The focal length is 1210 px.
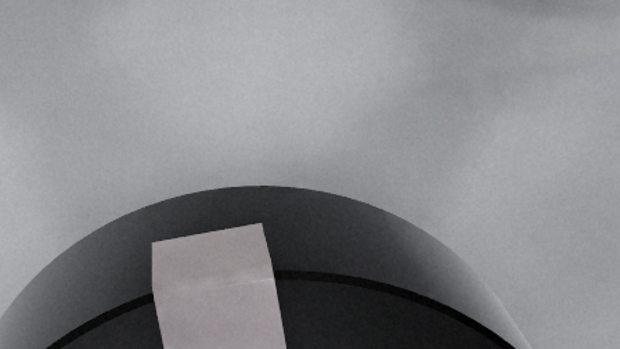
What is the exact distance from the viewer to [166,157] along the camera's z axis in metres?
0.142

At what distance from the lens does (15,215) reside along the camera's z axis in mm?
141

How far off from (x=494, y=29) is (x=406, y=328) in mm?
64

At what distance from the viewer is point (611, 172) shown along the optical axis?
15.1 cm

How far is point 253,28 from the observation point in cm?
14.0

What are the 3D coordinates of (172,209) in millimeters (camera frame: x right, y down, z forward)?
(-12, 3, 101)

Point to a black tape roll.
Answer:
(201, 295)

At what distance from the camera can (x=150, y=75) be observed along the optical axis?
139mm

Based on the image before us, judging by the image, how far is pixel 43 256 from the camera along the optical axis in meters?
0.143

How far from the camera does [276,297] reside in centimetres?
8.6

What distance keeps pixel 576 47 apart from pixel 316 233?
63 millimetres

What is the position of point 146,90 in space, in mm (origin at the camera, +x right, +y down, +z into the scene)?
(-19, -10, 140)

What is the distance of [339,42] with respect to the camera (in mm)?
142

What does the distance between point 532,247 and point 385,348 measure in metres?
0.067

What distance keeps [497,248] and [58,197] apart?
5.4cm
